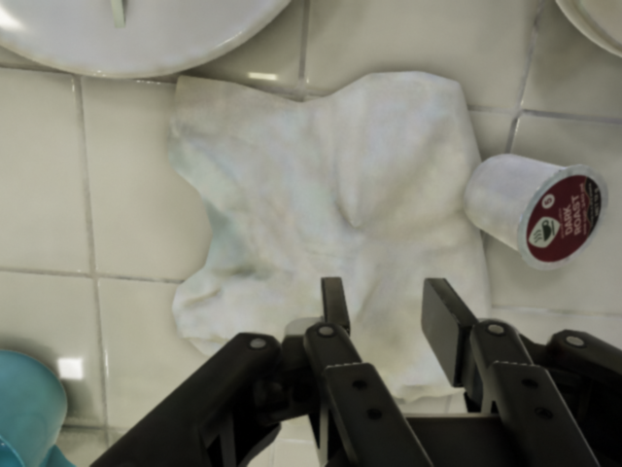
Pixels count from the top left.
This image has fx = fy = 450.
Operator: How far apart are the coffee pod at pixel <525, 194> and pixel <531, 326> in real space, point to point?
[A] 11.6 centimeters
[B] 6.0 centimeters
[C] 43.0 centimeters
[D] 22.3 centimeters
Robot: [A] 11.6 centimeters
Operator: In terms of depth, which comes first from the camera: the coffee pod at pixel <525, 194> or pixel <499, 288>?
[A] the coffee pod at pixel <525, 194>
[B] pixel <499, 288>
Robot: [A] the coffee pod at pixel <525, 194>
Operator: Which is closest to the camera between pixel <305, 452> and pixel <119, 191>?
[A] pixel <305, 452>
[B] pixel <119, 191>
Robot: [B] pixel <119, 191>
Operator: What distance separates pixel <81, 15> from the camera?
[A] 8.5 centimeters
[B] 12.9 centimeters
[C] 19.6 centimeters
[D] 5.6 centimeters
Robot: [C] 19.6 centimeters
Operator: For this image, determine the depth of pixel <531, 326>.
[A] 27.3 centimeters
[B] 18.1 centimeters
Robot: [A] 27.3 centimeters
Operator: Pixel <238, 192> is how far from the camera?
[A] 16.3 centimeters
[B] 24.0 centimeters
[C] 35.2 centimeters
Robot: [B] 24.0 centimeters
